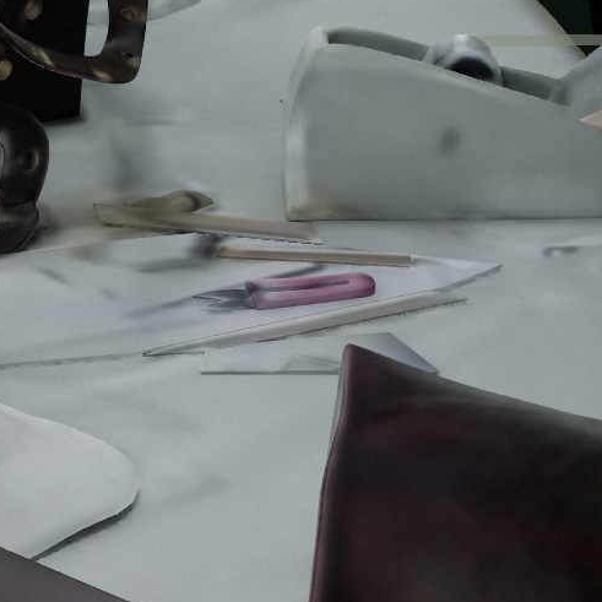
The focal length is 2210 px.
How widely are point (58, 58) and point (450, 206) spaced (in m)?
0.250

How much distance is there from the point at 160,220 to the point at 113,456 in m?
0.282

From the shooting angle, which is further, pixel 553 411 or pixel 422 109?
pixel 422 109

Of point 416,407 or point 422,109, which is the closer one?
point 416,407

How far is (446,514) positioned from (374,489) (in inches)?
1.22

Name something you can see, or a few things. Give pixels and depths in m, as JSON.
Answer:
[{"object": "tape dispenser", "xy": [486, 163], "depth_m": 1.285}, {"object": "studded bag", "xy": [15, 193], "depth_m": 1.278}, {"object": "pink thread snips", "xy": [240, 298], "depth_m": 1.189}]

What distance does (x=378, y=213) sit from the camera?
4.230 feet

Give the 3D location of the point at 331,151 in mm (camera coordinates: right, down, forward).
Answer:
(18, -87, 1279)

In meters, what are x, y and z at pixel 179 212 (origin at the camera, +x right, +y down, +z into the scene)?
(-0.071, -0.052, 1.290)

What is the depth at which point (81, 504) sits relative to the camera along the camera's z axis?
38.89 inches

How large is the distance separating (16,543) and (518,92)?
46.3 cm

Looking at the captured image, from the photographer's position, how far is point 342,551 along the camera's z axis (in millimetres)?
771

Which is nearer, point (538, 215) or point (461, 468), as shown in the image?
point (461, 468)

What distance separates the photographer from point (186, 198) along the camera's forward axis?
1.308 meters

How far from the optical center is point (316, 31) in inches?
50.71

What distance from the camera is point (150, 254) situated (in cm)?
124.2

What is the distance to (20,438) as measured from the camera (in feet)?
3.301

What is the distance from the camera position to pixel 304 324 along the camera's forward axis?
1.170 m
